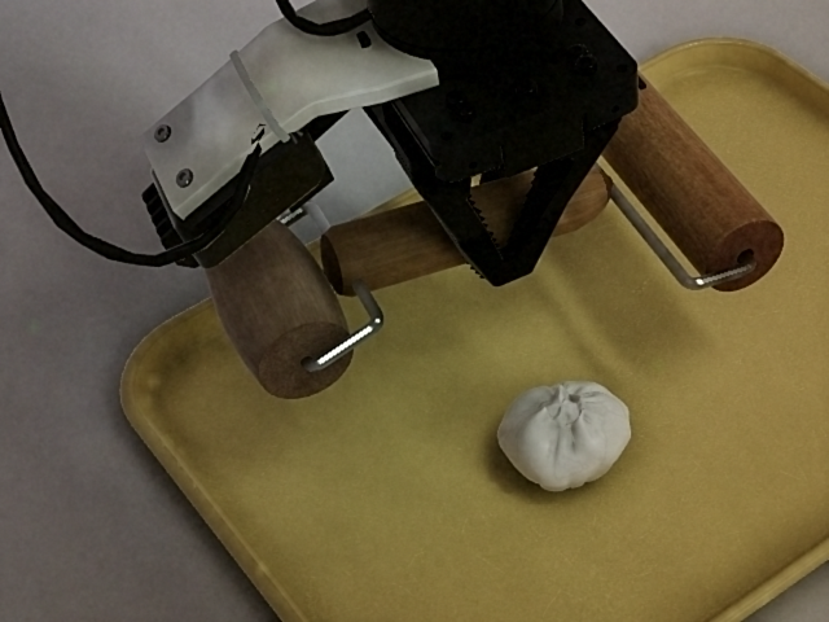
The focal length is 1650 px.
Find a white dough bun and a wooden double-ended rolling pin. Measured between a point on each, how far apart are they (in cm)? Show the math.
White dough bun: pixel (552, 432), depth ≈ 53.8 cm
Wooden double-ended rolling pin: pixel (298, 305), depth ≈ 51.8 cm
Difference in the image plane ≈ 9.1 cm
Depth difference = 53.8 - 51.8 = 2.0 cm
Straight-line distance = sqrt(difference in the image plane^2 + depth difference^2) = sqrt(9.1^2 + 2.0^2) = 9.3 cm
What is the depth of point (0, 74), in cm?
73.7
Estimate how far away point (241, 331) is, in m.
0.523
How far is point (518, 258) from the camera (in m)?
0.545
